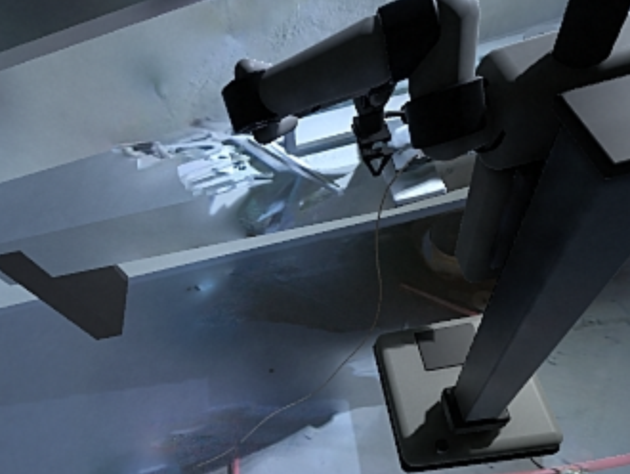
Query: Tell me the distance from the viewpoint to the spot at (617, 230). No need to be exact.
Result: 0.5 metres
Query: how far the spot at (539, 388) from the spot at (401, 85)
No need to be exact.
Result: 1.0 metres
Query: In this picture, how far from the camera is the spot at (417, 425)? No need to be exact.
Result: 1.2 metres
